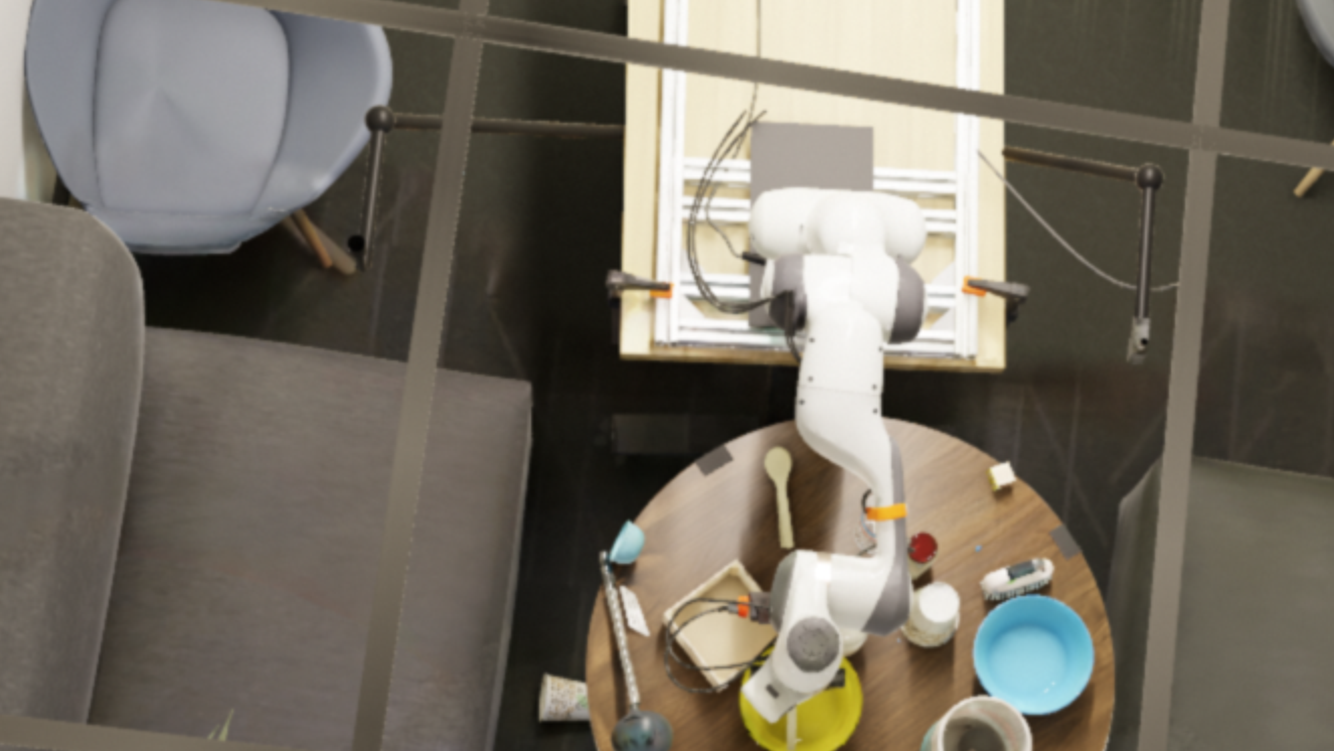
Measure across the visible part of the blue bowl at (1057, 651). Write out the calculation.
Real size: about 17.5 cm
Edges: (973, 655), (1094, 655)
Size in the image = 1094 - 973 = 121 px
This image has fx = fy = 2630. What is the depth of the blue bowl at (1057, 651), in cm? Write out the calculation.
Distance = focal length * real size / size in the image = 2630 * 17.5 / 121 = 380.4 cm
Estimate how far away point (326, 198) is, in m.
4.884
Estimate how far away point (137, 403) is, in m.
4.309
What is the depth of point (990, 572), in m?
3.886
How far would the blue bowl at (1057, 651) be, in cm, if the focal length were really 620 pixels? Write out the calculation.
Distance = focal length * real size / size in the image = 620 * 17.5 / 121 = 89.7 cm
